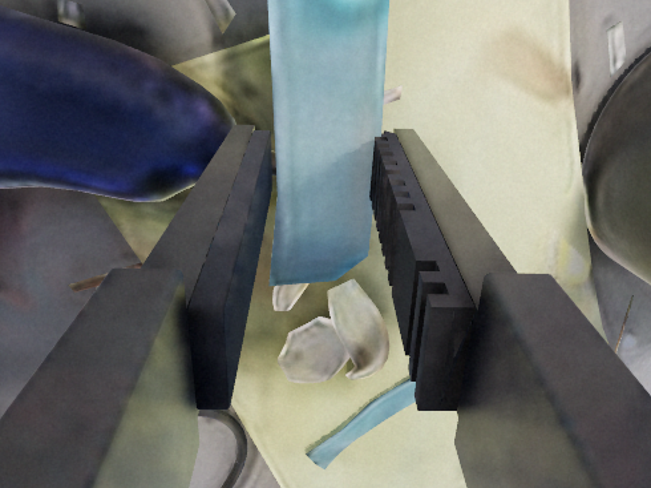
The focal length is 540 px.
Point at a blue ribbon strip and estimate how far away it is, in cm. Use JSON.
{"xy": [320, 0], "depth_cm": 8.0}
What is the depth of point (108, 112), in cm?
10.4
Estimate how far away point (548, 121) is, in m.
0.15
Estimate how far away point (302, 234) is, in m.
0.10
